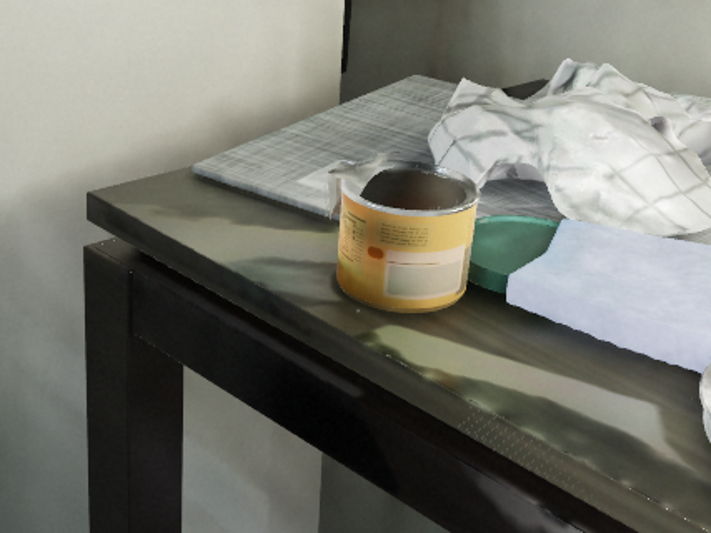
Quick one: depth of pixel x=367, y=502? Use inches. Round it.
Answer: 66 inches
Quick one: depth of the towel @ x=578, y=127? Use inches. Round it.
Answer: 40 inches
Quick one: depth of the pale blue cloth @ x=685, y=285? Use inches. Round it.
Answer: 34 inches
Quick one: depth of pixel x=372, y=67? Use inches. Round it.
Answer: 59 inches
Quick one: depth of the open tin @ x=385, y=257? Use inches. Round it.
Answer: 33 inches
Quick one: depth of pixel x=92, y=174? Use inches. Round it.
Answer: 45 inches
